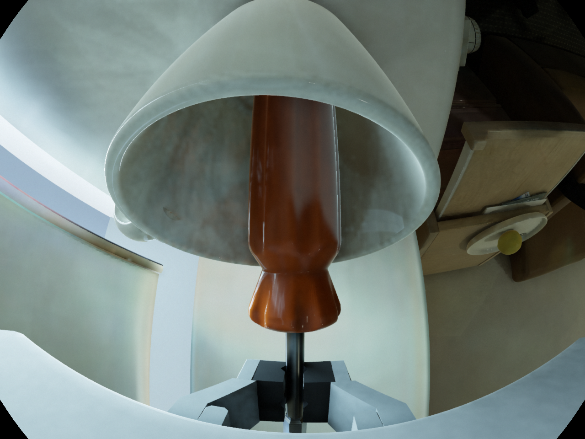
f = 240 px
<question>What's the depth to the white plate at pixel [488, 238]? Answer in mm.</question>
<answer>~484 mm</answer>
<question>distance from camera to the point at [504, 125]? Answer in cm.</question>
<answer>~22.0 cm</answer>
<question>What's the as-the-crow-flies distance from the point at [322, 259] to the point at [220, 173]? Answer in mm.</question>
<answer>~71 mm</answer>
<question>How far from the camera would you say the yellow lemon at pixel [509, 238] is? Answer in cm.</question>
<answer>~42.1 cm</answer>
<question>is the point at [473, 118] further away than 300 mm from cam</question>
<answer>yes</answer>
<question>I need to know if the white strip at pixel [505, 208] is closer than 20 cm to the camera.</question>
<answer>no</answer>
